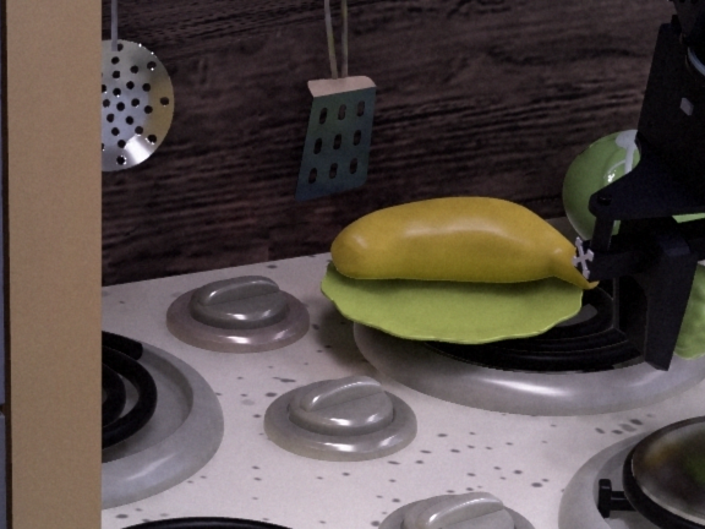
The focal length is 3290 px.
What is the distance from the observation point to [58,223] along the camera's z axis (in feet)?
2.715

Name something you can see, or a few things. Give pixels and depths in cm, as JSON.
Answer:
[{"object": "yellow banana", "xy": [480, 238], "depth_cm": 123.2}, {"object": "silver skimmer", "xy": [141, 54], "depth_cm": 123.8}, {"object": "slotted kitchen utensil", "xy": [324, 93], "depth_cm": 127.3}]

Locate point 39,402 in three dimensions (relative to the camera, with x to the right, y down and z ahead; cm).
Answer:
(-8.0, 3.5, 84.5)

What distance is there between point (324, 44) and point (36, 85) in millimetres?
488

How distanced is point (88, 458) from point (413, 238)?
39.0cm

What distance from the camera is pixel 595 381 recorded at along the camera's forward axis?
1.199m

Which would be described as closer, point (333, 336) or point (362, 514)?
point (362, 514)

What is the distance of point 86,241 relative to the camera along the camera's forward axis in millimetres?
833

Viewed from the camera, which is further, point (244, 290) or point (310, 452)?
point (244, 290)

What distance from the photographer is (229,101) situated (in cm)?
128.4

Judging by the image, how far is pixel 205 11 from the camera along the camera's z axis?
126.4 centimetres

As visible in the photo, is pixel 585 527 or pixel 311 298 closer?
pixel 585 527

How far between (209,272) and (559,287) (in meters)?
0.150

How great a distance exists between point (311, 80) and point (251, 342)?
110mm

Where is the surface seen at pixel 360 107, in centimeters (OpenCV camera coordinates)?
(0.3, -6.3, 131.0)

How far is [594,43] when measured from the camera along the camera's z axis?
134.6 centimetres

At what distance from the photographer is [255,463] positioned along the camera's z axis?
1.154 metres

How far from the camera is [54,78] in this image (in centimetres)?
81.2
